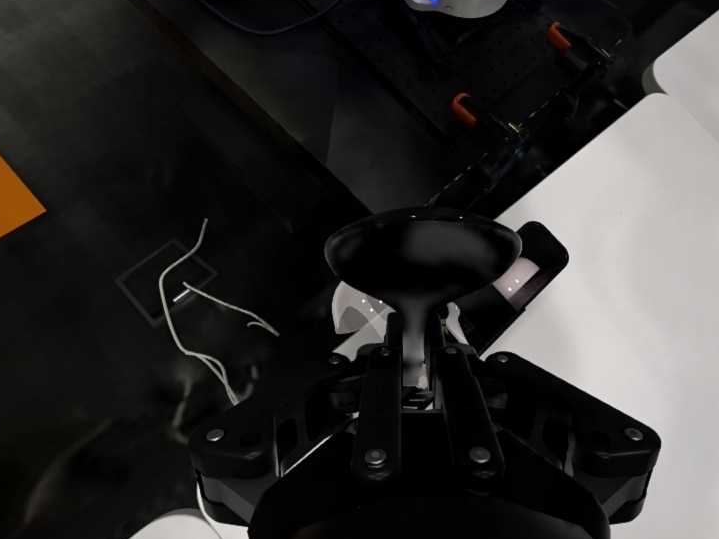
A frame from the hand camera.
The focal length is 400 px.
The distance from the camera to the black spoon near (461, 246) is 13 centimeters.
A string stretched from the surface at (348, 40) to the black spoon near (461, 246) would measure 50 centimeters.
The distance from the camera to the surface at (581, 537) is 6 centimeters.
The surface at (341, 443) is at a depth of 11 centimeters.
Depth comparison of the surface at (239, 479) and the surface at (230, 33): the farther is the surface at (230, 33).
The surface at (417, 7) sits 51 centimeters from the camera.
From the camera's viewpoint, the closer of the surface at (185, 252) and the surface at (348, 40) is the surface at (348, 40).
